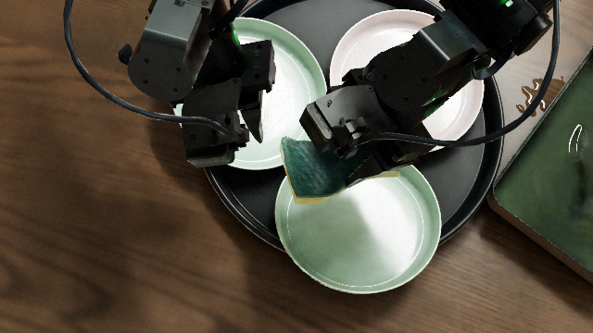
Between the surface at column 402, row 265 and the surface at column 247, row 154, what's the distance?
0.213 meters

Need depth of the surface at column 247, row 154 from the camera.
1.012 meters

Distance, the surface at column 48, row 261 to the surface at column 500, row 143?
0.529 meters

